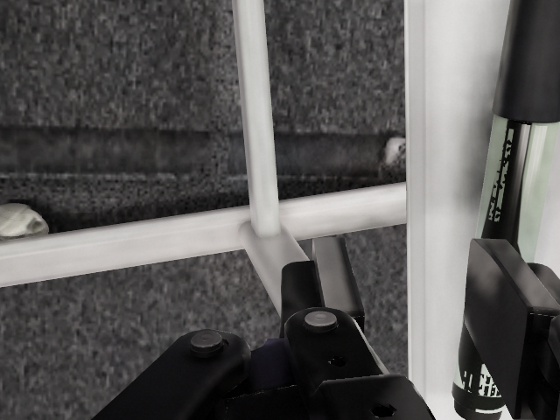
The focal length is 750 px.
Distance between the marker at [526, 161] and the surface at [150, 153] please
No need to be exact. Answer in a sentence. From the marker at [526, 161] to the surface at [150, 153] it is 32 inches.
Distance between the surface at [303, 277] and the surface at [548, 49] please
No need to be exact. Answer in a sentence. From the surface at [303, 277] to the surface at [548, 49] it is 4 inches.
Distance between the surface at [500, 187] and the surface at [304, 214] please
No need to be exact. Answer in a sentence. From the surface at [500, 187] to the surface at [304, 214] it is 29 inches.
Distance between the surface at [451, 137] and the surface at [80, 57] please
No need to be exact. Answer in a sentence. From the surface at [451, 137] to the surface at [80, 57] it is 31 inches.
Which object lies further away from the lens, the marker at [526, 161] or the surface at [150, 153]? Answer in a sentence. Between the surface at [150, 153] and the marker at [526, 161], the one that lies farther from the camera is the surface at [150, 153].
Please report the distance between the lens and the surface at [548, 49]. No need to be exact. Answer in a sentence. Looking through the camera, the surface at [548, 49] is about 8 inches away.
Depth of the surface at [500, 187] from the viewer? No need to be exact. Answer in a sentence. The surface at [500, 187] lies at roughly 8 inches from the camera.
